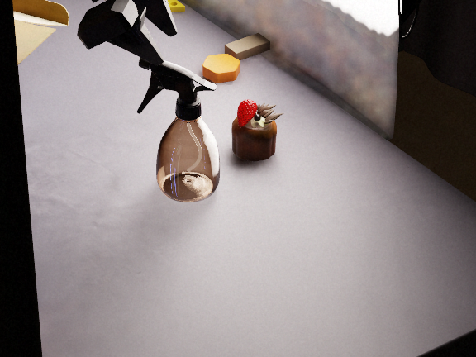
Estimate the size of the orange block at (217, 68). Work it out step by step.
Physical size ≈ 4.9 cm
Edges: (202, 68), (239, 68)
Size in pixels = 239 - 202 = 37 px
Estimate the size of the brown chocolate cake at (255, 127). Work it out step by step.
Physical size ≈ 7.0 cm
Edges: (248, 160), (260, 105)
Size in pixels = √((260 - 248)² + (160 - 105)²) = 56 px
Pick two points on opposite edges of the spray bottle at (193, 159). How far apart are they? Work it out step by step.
Physical size ≈ 7.4 cm
Edges: (157, 159), (219, 159)
Size in pixels = 219 - 157 = 62 px
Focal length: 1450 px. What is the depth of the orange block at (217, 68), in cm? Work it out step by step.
Depth = focal length · physical size / size in pixels = 1450 · 4.9 / 37 = 192.0 cm
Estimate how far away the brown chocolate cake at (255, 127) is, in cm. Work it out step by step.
Depth = focal length · physical size / size in pixels = 1450 · 7.0 / 56 = 181.2 cm
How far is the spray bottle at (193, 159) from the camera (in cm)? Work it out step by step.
Depth = focal length · physical size / size in pixels = 1450 · 7.4 / 62 = 173.1 cm
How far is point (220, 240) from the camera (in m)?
1.684
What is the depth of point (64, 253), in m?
1.651
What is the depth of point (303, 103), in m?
1.921
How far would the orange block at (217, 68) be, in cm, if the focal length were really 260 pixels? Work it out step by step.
Depth = focal length · physical size / size in pixels = 260 · 4.9 / 37 = 34.4 cm
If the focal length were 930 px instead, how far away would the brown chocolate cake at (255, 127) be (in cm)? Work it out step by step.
Depth = focal length · physical size / size in pixels = 930 · 7.0 / 56 = 116.2 cm
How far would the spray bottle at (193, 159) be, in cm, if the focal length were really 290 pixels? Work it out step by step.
Depth = focal length · physical size / size in pixels = 290 · 7.4 / 62 = 34.6 cm
